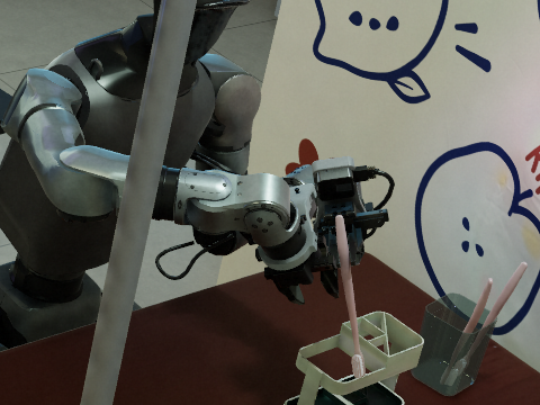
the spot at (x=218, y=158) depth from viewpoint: 2.7 m
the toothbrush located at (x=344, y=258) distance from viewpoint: 2.4 m
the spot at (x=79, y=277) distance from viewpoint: 2.7 m
